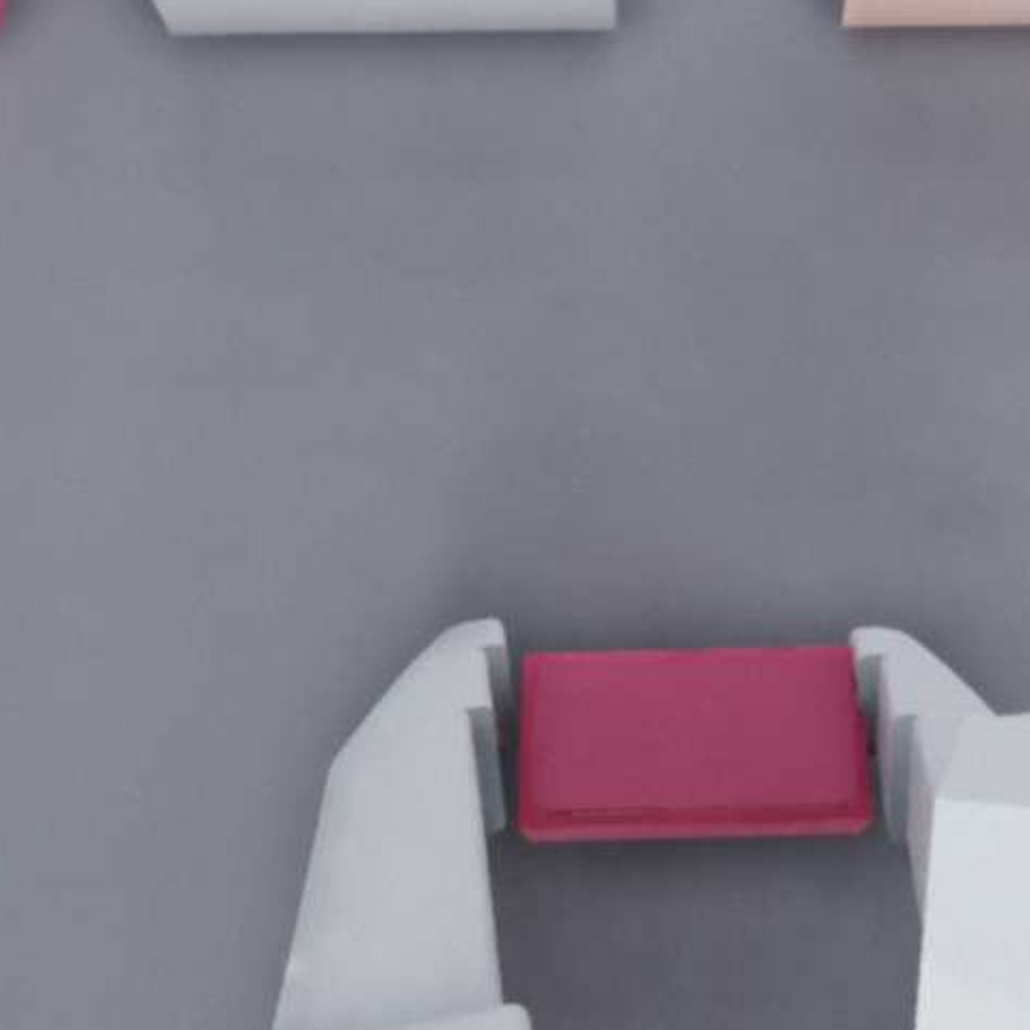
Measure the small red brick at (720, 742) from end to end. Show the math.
Actual size ≈ 3.2 cm
Endpoints: (520, 747), (865, 739)
Size in the image = √((865 − 520)² + (747 − 739)²) = 345 px
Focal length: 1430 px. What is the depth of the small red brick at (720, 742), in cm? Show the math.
Distance from the camera = focal length × actual size ÷ size in the image = 1430 × 3.2 ÷ 345 = 13.3 cm
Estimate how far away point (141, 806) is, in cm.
15.3
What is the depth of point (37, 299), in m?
0.180
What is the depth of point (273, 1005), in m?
0.144
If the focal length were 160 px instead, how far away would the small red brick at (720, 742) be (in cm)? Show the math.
Distance from the camera = focal length × actual size ÷ size in the image = 160 × 3.2 ÷ 345 = 1.5 cm
